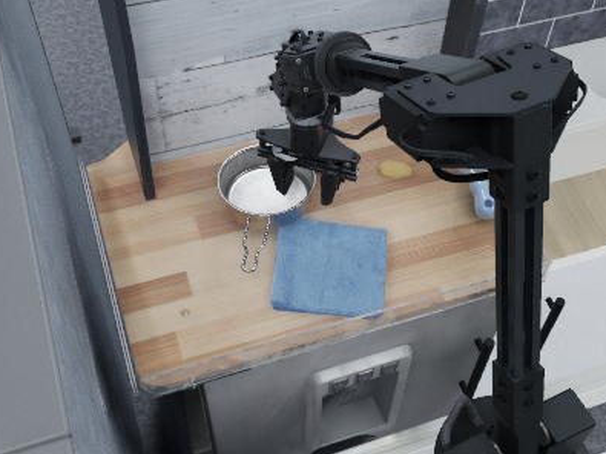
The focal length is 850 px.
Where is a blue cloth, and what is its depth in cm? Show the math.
Location: (309, 270)
Edge pixels: (274, 262), (384, 274)
Size in pixels = √((384 − 274)² + (274 − 262)²) = 111 px
Physical size ≈ 10.7 cm
Depth = focal length × physical size ÷ size in pixels = 850 × 10.7 ÷ 111 = 81.9 cm
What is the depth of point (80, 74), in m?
1.795
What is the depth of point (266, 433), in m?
0.975
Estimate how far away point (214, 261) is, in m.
0.829
